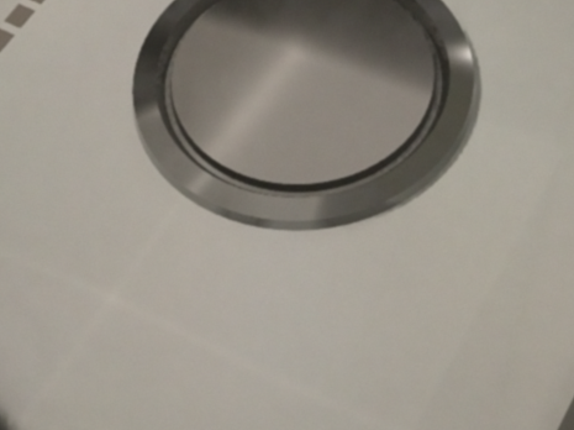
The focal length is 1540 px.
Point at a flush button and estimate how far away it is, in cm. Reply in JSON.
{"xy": [326, 80], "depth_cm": 29.0}
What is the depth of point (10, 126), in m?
0.291
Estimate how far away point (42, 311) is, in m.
0.268
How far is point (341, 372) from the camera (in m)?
0.259
